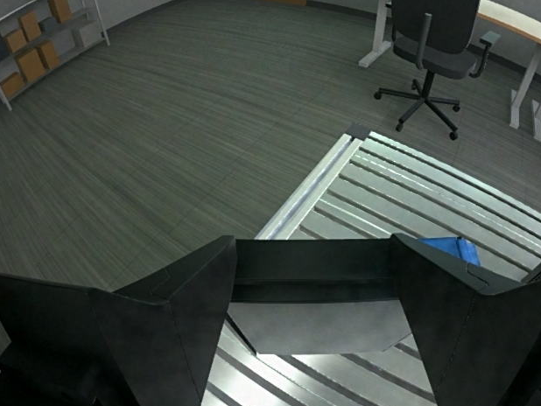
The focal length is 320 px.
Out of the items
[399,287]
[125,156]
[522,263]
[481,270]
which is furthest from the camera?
[125,156]

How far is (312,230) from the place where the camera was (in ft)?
1.431

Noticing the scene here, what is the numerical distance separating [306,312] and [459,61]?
188.5 cm

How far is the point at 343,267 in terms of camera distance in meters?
0.114

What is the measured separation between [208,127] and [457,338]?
1.949m

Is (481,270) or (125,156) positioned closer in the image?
(481,270)

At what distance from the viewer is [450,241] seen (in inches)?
4.24

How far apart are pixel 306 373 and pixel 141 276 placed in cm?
113.2

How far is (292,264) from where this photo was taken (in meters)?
0.117

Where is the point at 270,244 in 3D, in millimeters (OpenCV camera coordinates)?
(0, 16, 122)

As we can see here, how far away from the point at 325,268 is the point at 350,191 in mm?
379

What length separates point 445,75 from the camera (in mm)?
1411

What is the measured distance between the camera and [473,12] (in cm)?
104.3

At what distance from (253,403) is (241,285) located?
0.259 metres

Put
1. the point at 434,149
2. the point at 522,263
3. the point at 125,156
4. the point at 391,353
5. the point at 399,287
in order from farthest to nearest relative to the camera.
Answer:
the point at 125,156 > the point at 434,149 > the point at 522,263 > the point at 391,353 > the point at 399,287

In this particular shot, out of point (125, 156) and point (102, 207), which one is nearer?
point (102, 207)

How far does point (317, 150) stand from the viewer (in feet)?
5.574

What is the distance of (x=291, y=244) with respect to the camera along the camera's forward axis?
0.399ft

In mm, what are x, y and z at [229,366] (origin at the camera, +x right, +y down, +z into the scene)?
(-49, 186, 326)

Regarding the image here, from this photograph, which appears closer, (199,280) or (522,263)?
(199,280)

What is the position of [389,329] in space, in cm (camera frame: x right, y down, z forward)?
(6.4, 6.9, 15.4)

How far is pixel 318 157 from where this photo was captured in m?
1.663

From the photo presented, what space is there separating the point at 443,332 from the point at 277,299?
0.062 metres
